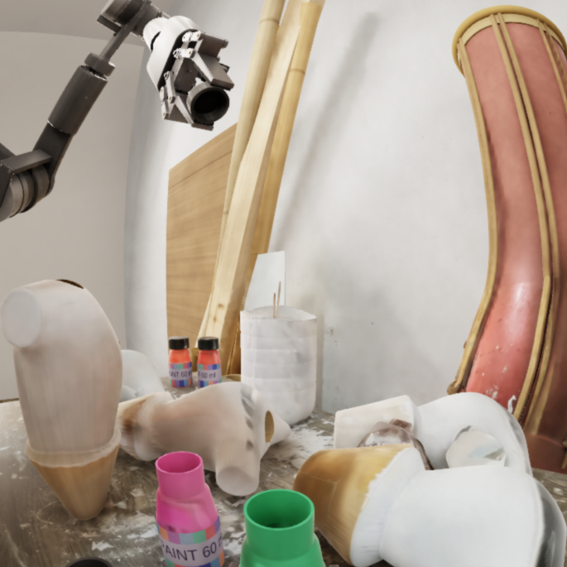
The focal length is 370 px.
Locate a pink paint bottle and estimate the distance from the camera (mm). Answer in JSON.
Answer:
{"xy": [178, 530], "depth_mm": 172}

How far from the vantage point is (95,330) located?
23.0 cm

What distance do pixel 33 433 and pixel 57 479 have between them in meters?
0.037

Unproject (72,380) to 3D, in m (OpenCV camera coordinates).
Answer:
(-0.137, 0.059, 0.208)

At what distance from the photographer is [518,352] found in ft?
1.241

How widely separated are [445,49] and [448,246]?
44.6cm

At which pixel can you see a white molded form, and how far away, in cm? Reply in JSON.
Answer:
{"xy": [62, 388], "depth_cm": 20.5}

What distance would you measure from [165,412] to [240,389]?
76 millimetres

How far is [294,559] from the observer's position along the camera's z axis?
0.114 metres

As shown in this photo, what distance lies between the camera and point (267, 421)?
34.3 centimetres

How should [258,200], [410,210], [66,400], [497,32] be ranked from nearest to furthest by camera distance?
[66,400] < [497,32] < [410,210] < [258,200]

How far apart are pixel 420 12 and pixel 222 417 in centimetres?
92.3

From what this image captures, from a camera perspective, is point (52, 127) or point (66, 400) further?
point (52, 127)

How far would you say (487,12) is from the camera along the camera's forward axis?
1.390ft

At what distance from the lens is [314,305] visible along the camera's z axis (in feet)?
2.868

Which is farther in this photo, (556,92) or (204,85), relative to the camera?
(556,92)

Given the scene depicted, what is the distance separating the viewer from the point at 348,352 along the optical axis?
814 mm

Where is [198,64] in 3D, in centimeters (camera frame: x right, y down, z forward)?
(-8.2, -20.7, 30.6)

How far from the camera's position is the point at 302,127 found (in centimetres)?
92.0
